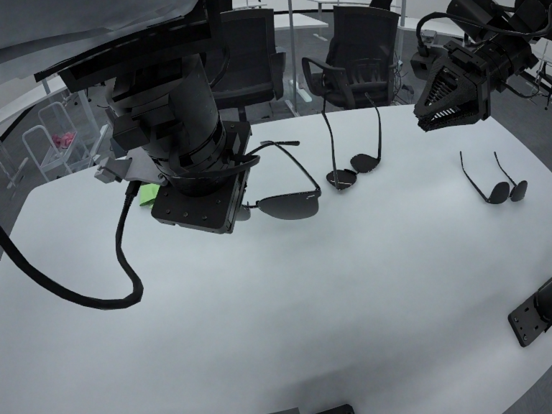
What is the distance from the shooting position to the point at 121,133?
0.108 meters

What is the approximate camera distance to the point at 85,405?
10.21 inches

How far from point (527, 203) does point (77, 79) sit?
0.808 metres

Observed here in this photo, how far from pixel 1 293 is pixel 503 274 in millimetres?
1079

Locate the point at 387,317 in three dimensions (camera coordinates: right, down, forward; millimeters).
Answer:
(163, 161, 348)

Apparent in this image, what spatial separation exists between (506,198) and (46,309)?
1006mm

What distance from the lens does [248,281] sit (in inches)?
16.01

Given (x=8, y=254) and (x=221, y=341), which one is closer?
(x=8, y=254)

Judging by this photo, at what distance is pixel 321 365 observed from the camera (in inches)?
12.30

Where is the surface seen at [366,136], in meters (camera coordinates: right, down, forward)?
(0.233, -0.180, 0.648)

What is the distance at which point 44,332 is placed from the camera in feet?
1.093

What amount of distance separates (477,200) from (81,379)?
32.84 inches

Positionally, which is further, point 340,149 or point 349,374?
point 340,149

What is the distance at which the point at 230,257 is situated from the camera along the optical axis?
43.8 cm

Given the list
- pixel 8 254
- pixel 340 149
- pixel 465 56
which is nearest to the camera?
pixel 8 254

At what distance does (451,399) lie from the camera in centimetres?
24.7

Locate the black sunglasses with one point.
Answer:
(499, 192)

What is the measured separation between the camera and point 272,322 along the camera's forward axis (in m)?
0.360
